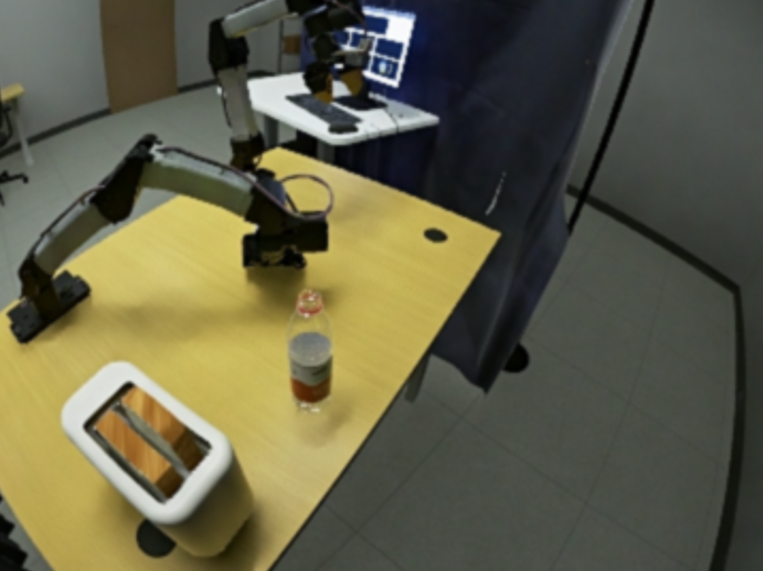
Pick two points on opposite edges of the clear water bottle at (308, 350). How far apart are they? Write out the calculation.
Real size ≈ 5.6 cm
Endpoints: (288, 350), (331, 350)
Size in pixels = 331 − 288 = 43 px
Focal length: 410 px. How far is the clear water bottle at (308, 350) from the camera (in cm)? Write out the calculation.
Distance from the camera = focal length × real size ÷ size in pixels = 410 × 5.6 ÷ 43 = 53.4 cm
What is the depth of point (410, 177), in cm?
202.0
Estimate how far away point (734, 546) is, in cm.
99.1
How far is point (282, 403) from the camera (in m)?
0.615
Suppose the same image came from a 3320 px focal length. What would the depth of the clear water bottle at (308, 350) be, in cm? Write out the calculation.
Distance from the camera = focal length × real size ÷ size in pixels = 3320 × 5.6 ÷ 43 = 432.4 cm
